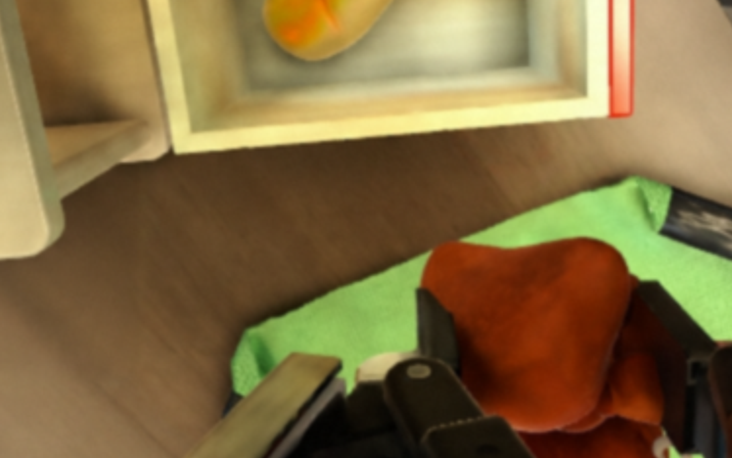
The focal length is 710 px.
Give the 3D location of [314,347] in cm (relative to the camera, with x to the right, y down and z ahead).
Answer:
(-2.1, 4.9, 30.2)

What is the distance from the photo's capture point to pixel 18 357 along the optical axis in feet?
1.021

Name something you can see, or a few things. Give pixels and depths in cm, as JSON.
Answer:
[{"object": "yellow toy bread", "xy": [333, 18], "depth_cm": 23.5}]

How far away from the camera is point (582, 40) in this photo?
0.595 feet

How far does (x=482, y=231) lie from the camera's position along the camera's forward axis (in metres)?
0.284

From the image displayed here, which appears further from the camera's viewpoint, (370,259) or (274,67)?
(370,259)

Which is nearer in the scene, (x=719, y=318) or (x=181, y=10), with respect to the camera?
(x=181, y=10)

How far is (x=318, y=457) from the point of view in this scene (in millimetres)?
112

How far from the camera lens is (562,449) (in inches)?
6.01

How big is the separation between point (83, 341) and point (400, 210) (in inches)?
5.71

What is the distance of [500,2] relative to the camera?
25.2 cm

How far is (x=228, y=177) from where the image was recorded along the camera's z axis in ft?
0.927

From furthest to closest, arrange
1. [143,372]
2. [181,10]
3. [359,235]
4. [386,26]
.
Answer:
[143,372] > [359,235] > [386,26] > [181,10]

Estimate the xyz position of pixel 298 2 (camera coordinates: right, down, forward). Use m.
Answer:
(-0.022, -0.075, 0.233)

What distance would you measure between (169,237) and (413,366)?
0.193m

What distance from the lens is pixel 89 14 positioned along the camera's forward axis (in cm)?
25.5

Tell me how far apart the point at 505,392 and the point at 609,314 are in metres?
0.025

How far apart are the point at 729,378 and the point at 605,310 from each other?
0.026m
